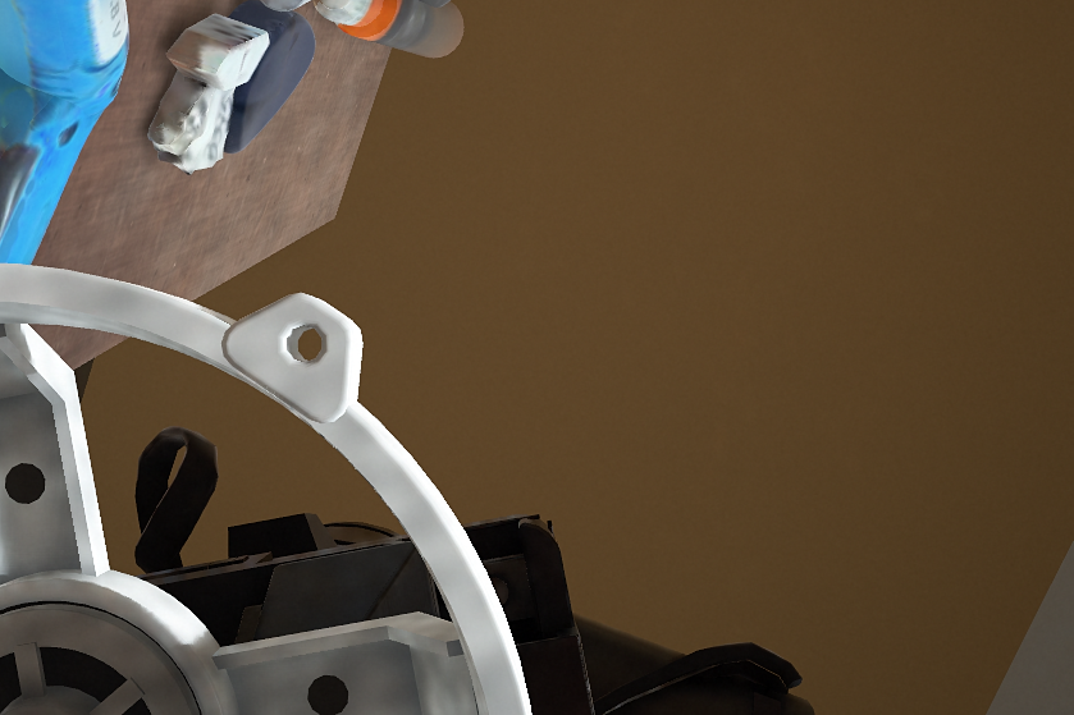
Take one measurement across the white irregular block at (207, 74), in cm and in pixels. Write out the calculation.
Real span ~ 8.8 cm
Opposite edges: (170, 163), (230, 19)
Span in the image = sqrt((230 - 170)**2 + (163 - 19)**2) = 156 px
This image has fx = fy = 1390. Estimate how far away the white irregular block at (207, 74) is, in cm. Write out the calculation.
Depth = focal length * real span / span in the image = 1390 * 8.8 / 156 = 78.4 cm
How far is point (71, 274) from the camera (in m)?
0.107
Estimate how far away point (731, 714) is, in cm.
28.1
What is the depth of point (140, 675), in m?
0.126
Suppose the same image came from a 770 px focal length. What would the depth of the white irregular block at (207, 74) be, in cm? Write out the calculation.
Depth = focal length * real span / span in the image = 770 * 8.8 / 156 = 43.4 cm
